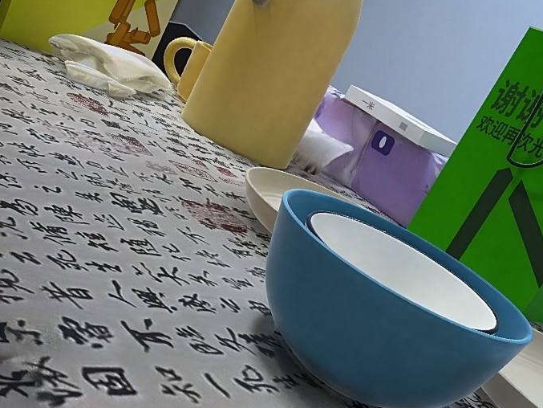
Depth estimate for the blue bowl at (x=370, y=367), please. I need it in m.
Looks like 0.311 m.
Looking at this photo, what's the depth of the white glove at (x=93, y=65)? I need it in m.
About 0.755 m.
Which has the lower depth value, point (x=242, y=14) or point (x=264, y=172)?
Looks like point (x=264, y=172).
Need the farther of the yellow thermos jug at (x=279, y=51) and the flat white box at (x=387, y=110) from the camera.
The farther one is the flat white box.
Estimate how far from the lens point (x=443, y=173) is. I need it in m.
Depth: 0.781 m.
What's the z-distance of point (x=354, y=380) from the camera? I need it in m.
Roughly 0.321 m.
